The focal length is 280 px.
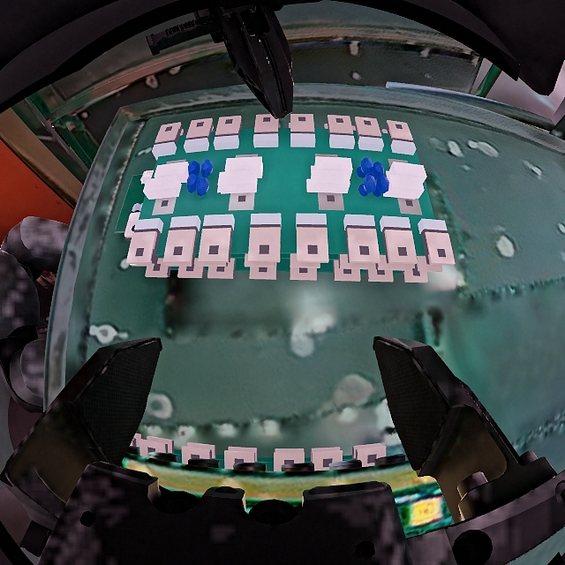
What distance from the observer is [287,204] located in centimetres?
14.2

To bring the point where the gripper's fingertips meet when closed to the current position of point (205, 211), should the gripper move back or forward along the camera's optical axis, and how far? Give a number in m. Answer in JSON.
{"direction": "forward", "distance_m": 0.038}

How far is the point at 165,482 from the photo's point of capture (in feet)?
0.331

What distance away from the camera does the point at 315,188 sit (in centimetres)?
14.0

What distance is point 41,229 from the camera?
347 mm

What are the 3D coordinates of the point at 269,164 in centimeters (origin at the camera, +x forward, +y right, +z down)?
(15.1, -0.7, -6.7)

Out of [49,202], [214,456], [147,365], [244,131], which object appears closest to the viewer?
[147,365]

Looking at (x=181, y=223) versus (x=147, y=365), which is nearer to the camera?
(x=147, y=365)

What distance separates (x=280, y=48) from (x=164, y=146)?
9.3cm

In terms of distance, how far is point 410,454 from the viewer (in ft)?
0.209

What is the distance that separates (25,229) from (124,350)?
1.493 feet

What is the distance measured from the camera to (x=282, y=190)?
14.5 centimetres

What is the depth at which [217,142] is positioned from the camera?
5.96 inches

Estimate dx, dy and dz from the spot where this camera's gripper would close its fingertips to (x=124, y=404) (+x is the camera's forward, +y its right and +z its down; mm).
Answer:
(-34, -42, 12)

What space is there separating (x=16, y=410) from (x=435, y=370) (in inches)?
35.67

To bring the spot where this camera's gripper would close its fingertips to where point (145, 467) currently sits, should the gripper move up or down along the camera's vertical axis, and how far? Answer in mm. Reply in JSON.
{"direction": "down", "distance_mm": 64}

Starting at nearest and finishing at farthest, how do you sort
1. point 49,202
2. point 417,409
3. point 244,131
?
point 417,409, point 244,131, point 49,202

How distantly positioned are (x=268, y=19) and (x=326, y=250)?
140mm

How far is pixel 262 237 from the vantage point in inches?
5.09

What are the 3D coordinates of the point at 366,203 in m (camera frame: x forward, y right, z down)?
(0.142, 0.045, -0.042)

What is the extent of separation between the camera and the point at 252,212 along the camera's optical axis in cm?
14.1

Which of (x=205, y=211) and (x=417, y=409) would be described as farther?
(x=205, y=211)

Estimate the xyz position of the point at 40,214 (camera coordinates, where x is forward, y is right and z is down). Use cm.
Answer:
(60.5, -72.6, -20.2)

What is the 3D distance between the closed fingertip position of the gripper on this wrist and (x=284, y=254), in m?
0.055

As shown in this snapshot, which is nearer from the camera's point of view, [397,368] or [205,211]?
[397,368]

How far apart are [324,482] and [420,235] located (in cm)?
13.0

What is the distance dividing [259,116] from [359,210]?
0.089 meters
